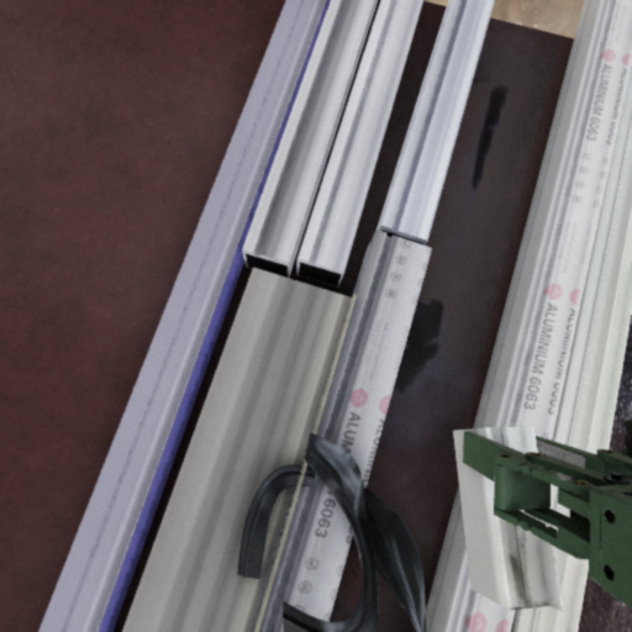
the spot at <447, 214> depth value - 54cm
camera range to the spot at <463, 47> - 53cm
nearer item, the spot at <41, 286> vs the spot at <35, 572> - the spot at <35, 572>
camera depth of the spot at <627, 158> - 52cm
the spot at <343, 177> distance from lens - 48cm
